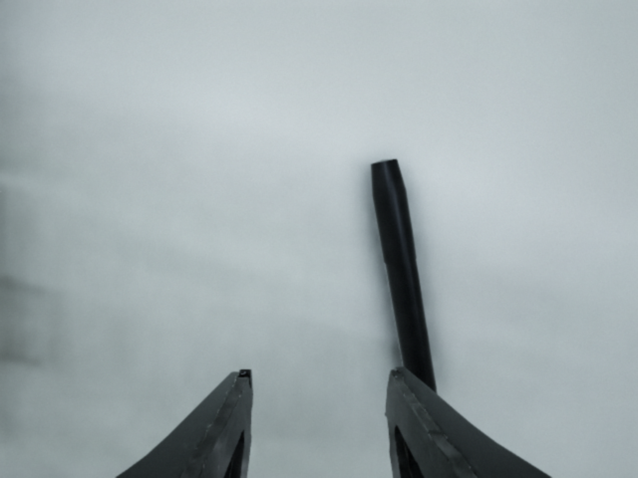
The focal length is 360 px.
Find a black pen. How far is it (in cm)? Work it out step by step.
Pixel: (409, 291)
Edges: (387, 280), (418, 275)
Span in the image = √((418 - 387)² + (280 - 275)²) = 31 px
True span ≈ 1.2 cm
Depth = focal length × true span / span in the image = 360 × 1.2 / 31 = 13.9 cm
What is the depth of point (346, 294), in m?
0.16
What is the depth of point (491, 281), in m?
0.16
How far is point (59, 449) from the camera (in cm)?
16.7
